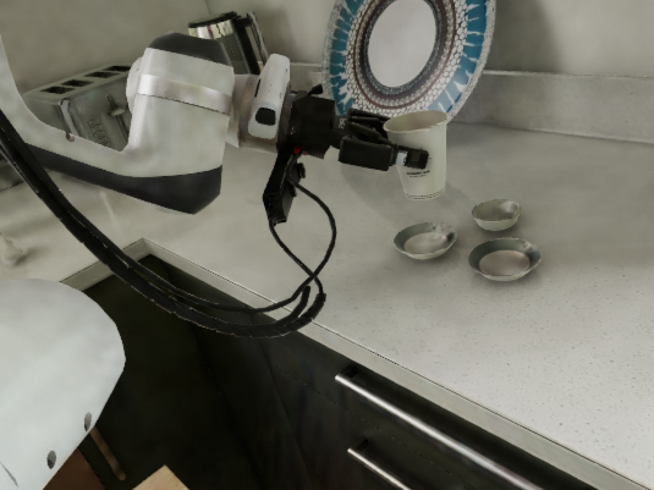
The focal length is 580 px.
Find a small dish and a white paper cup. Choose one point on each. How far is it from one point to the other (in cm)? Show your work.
Small dish: at (504, 260), depth ≈ 75.8 cm
White paper cup: at (400, 128), depth ≈ 73.9 cm
Difference in the image plane ≈ 21.6 cm
Depth difference = 75.8 − 73.9 = 1.9 cm
Distance = √(difference in the image plane² + depth difference²) = √(21.6² + 1.9²) = 21.7 cm
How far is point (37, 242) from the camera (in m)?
1.12
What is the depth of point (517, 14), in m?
1.04
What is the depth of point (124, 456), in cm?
116.1
